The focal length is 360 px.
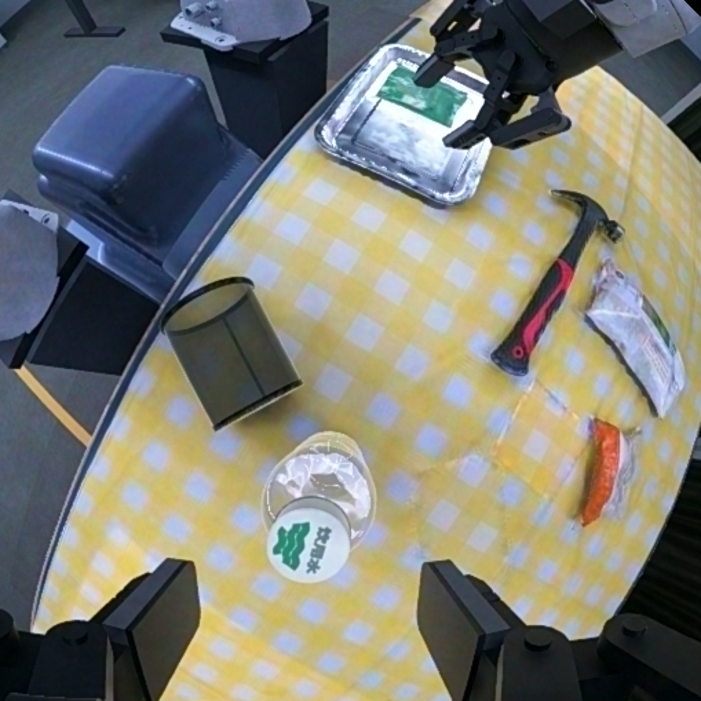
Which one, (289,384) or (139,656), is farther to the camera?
(289,384)

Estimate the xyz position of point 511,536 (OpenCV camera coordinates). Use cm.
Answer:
(17.7, 19.3, 32.8)

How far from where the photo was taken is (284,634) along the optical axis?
11.49 inches

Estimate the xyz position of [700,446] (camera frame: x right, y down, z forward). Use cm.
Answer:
(84.5, 20.0, 56.4)

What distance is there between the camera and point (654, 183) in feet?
1.394

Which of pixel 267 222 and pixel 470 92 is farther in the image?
pixel 470 92

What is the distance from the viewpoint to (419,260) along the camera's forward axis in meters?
0.356

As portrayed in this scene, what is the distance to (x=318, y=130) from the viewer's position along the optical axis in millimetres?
346

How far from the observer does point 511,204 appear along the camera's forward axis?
37.8 cm

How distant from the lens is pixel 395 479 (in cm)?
32.5

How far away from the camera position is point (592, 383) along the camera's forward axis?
35.9 cm

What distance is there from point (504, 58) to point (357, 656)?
1.791 ft

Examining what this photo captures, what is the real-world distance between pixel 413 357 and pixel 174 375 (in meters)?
0.230

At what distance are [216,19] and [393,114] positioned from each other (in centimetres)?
28.6

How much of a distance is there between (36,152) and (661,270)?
89.6cm

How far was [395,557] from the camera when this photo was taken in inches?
12.39

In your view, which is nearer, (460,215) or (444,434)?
(444,434)
